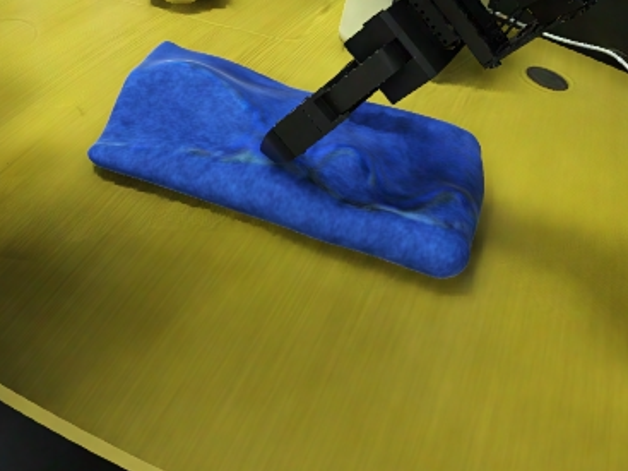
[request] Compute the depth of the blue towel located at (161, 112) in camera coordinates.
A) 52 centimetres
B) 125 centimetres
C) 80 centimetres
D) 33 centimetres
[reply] A
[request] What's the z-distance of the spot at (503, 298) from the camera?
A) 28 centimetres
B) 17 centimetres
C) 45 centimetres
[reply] C
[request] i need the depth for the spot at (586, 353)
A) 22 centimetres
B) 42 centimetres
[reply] B
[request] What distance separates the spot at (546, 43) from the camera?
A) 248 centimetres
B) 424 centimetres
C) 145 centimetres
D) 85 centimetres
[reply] D
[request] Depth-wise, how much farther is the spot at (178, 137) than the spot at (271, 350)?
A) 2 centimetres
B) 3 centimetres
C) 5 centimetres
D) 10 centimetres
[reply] D
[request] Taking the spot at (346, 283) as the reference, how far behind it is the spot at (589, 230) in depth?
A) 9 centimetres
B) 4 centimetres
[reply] A
